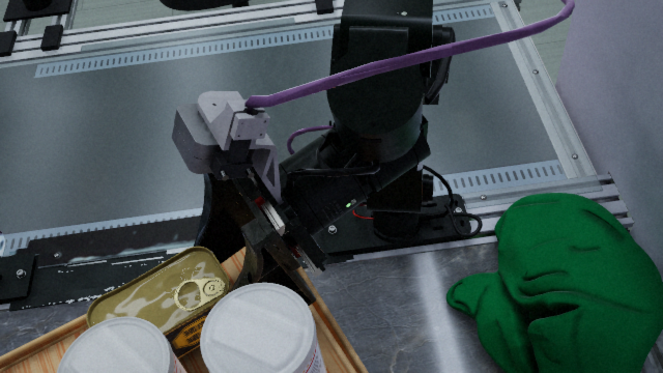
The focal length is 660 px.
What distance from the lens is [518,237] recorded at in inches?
33.17

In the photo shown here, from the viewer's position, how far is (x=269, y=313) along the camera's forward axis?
38.2 centimetres

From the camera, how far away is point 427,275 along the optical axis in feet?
2.888

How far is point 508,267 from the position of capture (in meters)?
0.822

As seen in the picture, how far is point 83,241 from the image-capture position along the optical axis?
95.0 centimetres

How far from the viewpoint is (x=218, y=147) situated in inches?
15.45

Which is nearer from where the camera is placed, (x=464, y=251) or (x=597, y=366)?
(x=597, y=366)

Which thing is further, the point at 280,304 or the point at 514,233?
the point at 514,233

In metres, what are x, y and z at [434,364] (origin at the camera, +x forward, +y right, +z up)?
(0.802, 0.124, -0.214)

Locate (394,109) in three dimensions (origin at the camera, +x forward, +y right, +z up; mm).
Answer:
(385, 36, 45)

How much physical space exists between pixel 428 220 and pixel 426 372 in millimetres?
210

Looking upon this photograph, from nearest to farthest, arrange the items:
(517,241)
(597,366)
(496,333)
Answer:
(597,366) → (496,333) → (517,241)

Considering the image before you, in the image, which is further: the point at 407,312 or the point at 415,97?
the point at 407,312

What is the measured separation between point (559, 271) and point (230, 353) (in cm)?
51.9

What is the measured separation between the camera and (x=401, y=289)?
2.853ft

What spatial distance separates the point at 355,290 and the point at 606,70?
46.2 centimetres

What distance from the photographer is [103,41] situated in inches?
49.14

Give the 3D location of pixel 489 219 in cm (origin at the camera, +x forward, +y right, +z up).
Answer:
(92.6, 22.0, -4.5)

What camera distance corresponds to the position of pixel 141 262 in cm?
92.4

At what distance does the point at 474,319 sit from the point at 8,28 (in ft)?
3.450

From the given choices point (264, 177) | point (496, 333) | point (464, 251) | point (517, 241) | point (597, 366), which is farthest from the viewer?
point (464, 251)

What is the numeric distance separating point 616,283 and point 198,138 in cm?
58.3

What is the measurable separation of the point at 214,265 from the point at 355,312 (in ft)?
1.296
